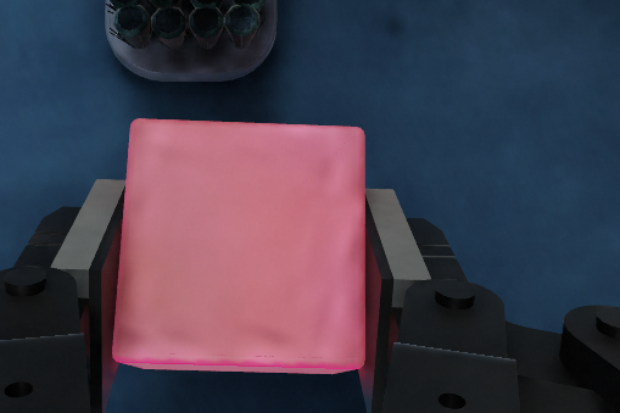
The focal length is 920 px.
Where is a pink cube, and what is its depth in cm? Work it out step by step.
Location: (256, 266)
Edge pixels: (238, 371), (247, 123)
Apparent size = √((247 − 238)² + (371 − 123)²) = 248 px
Physical size ≈ 3.6 cm
Distance = focal length × physical size ÷ apparent size = 920 × 3.6 ÷ 248 = 13.4 cm
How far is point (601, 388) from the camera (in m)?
0.101
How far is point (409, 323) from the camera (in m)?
0.106
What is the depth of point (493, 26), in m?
0.212
